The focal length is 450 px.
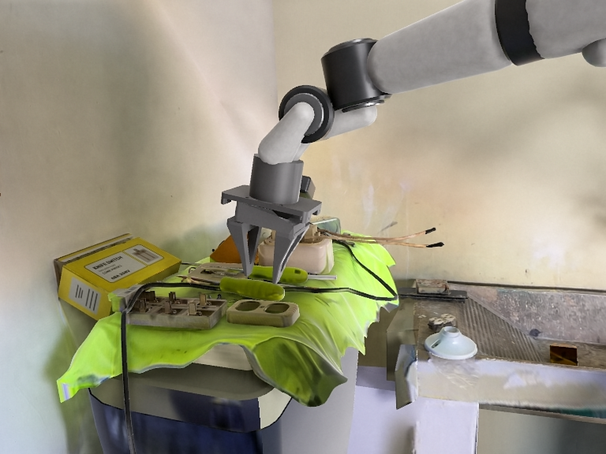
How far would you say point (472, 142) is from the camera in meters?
1.27

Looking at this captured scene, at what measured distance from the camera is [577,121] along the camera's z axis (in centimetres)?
118.8

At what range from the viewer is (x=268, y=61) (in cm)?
132.0

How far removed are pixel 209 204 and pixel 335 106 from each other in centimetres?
65.5

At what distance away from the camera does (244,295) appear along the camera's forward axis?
620 mm

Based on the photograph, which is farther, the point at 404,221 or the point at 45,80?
the point at 404,221

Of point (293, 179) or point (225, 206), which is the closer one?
point (293, 179)

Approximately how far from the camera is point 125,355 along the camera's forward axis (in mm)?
520

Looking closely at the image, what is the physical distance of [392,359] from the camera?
43.21 inches

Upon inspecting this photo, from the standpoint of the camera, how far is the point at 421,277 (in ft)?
4.60

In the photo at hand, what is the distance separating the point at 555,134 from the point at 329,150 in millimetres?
622

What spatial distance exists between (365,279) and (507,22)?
544mm

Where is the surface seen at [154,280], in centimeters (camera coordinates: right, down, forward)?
(-23.6, 8.4, 71.3)

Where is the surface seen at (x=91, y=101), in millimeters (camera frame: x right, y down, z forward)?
(-332, -198, 707)

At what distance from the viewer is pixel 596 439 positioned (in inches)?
54.10

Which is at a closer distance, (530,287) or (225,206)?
(225,206)

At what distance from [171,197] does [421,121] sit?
2.487 ft
